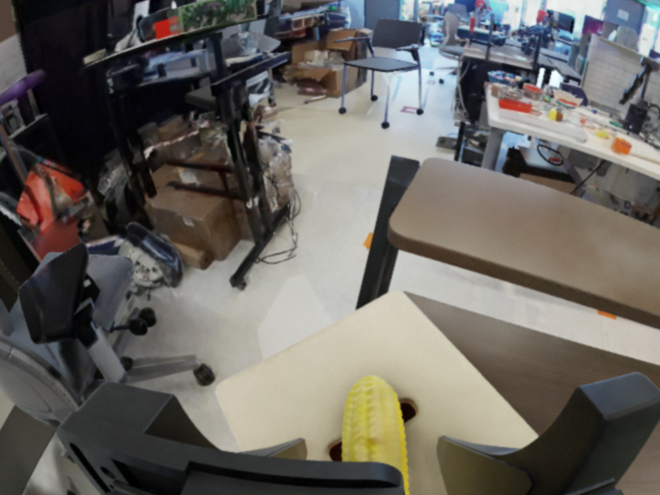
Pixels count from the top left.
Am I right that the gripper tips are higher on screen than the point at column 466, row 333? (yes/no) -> No
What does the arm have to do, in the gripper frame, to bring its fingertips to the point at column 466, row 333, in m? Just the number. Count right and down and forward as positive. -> (0.106, 0.052, 0.188)
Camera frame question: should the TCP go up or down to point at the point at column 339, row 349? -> up
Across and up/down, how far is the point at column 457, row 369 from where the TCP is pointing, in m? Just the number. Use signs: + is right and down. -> (0.055, -0.005)
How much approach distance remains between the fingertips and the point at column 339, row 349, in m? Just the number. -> 0.069
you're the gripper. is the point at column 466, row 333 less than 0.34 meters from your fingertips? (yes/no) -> Yes
